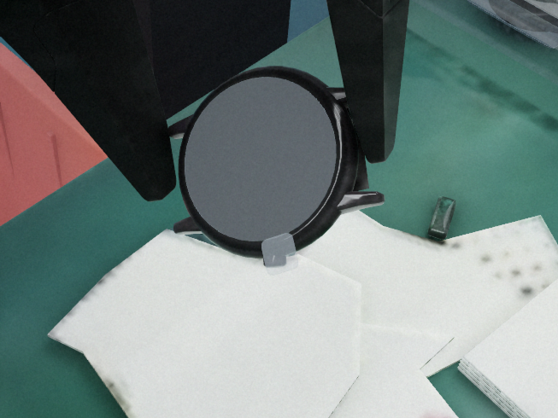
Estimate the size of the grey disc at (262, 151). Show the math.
Real size ≈ 3.9 cm
Edge pixels: (229, 236), (291, 81)
Apparent size = √((291 - 229)² + (236 - 81)²) = 167 px
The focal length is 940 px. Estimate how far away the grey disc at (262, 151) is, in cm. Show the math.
Distance from the camera = focal length × real size / apparent size = 940 × 3.9 / 167 = 22.0 cm
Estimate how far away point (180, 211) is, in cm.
37.9
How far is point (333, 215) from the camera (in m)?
0.213
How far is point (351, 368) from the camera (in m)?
0.334
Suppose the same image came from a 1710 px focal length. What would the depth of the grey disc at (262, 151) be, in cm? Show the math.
Distance from the camera = focal length × real size / apparent size = 1710 × 3.9 / 167 = 39.9 cm
